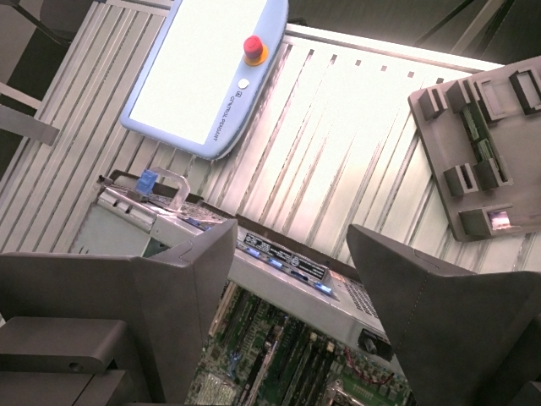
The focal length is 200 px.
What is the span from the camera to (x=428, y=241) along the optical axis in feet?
0.88

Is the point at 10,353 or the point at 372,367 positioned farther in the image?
the point at 372,367

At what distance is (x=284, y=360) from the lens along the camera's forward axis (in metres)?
0.26

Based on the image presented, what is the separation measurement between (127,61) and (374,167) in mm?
530

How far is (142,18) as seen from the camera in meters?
0.44

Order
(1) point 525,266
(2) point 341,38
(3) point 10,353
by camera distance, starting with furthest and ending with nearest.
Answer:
(2) point 341,38 > (1) point 525,266 > (3) point 10,353

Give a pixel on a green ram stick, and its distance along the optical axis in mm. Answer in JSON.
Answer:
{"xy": [483, 136], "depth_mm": 247}

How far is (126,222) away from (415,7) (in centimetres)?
178.6

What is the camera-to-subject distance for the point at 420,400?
0.06 metres

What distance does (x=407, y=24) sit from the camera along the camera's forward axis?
3.790ft

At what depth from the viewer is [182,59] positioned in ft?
1.15

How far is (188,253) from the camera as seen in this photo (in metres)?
0.07

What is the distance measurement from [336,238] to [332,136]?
0.16 m

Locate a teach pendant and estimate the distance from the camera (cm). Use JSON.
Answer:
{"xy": [186, 68], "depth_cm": 34.4}

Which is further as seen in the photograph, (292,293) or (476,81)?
(476,81)

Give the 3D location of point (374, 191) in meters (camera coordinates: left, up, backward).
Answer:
(-0.151, 0.016, -0.291)

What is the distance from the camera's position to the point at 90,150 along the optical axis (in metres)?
0.42

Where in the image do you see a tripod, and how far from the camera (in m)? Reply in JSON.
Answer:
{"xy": [489, 37], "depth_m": 0.715}

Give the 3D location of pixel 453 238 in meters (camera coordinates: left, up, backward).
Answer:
(-0.240, -0.046, -0.263)

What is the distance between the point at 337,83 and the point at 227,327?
1.328 ft
